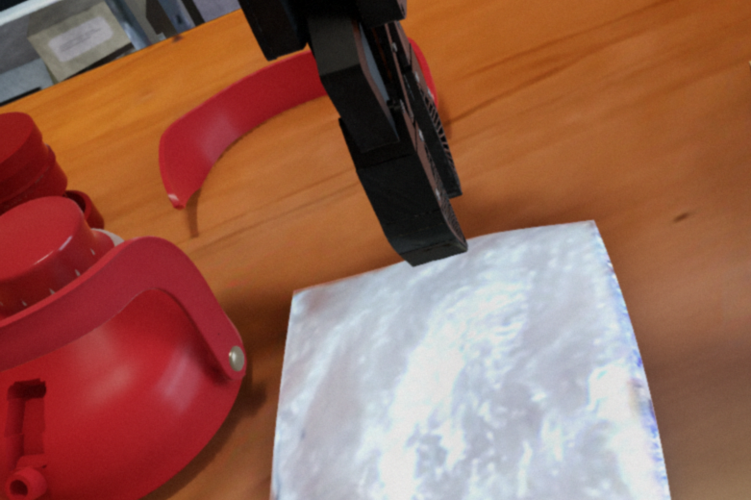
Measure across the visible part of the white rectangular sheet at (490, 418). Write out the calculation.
True span ≈ 15.6 cm
Opposite edges: (271, 477), (646, 377)
Apparent span = sqrt((646 - 271)^2 + (477 - 377)^2) = 388 px
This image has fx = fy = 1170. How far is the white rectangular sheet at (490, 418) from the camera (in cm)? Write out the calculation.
Distance = focal length * true span / apparent span = 1170 * 15.6 / 388 = 47.0 cm
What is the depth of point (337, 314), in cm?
52.9
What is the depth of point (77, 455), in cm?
47.1
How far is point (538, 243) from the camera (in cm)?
52.2
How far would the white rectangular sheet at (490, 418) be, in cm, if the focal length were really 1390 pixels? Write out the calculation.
Distance = focal length * true span / apparent span = 1390 * 15.6 / 388 = 55.9 cm
